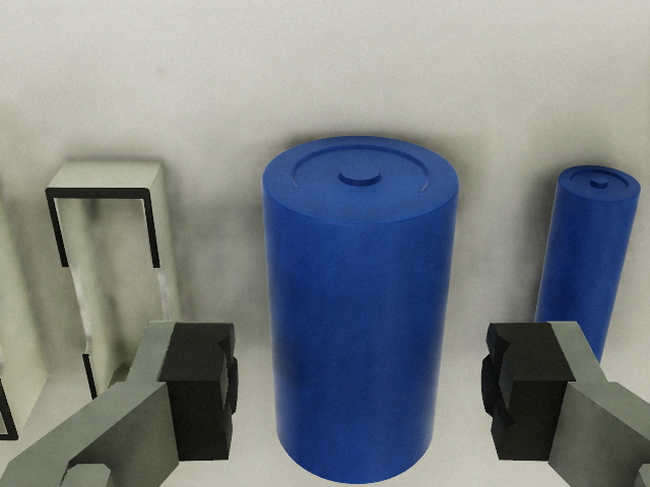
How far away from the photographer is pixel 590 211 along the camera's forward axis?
0.405 feet

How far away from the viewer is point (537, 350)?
113mm

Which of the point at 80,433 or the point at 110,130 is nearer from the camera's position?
the point at 80,433

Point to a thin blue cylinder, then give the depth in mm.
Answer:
(599, 217), 123 mm

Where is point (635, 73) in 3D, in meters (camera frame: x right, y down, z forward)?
(0.055, -0.030, 0.124)

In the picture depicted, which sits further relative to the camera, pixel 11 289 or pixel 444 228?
pixel 11 289

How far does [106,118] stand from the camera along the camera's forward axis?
12.8 centimetres

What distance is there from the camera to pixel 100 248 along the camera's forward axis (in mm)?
143

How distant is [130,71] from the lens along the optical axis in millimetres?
124

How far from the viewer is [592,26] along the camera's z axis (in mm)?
120

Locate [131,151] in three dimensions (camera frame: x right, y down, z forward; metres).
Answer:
(-0.036, -0.017, 0.132)

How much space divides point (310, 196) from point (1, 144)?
0.063 meters

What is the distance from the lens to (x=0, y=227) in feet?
0.444

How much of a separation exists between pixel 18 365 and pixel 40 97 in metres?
0.056

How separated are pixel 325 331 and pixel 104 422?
0.120 ft

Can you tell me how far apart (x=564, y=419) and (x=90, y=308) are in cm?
9.2

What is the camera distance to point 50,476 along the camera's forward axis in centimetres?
8.9

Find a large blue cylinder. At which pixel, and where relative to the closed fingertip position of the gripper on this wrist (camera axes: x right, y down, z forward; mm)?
[337,319], offset (-4, -7, -15)

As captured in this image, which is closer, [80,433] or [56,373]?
[80,433]
